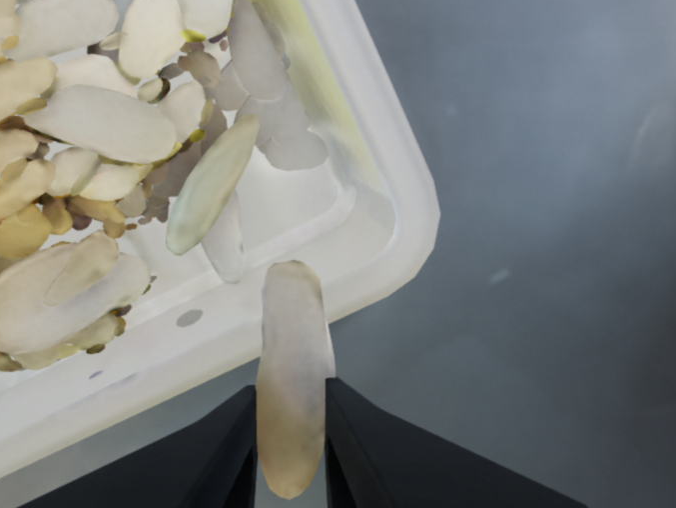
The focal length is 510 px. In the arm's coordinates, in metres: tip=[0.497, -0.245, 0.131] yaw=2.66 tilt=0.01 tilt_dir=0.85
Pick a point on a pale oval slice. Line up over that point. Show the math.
Pale oval slice: pixel (76, 119)
Going straight down, the gripper lands at: (293, 340)
Offset right in the image: about -0.057 m
Offset up in the image: about 0.066 m
Image right, in the arm's axes = (cos(yaw), sin(yaw)) = (cos(2.66), sin(2.66)) = (-0.886, 0.463)
Image up, in the arm's axes = (-sin(yaw), cos(yaw)) = (-0.463, -0.886)
Move = offset right * image right + offset up * image up = -0.057 * (-0.886, 0.463) + 0.066 * (-0.463, -0.886) = (0.020, -0.085) m
Goal = tip + move = (0.497, -0.245) + (0.020, -0.085) = (0.517, -0.330) m
Distance to move = sqrt(0.020^2 + (-0.085)^2) = 0.087 m
Lined up to begin with (within 0.02 m)? 0.087 >= 0.02, so no
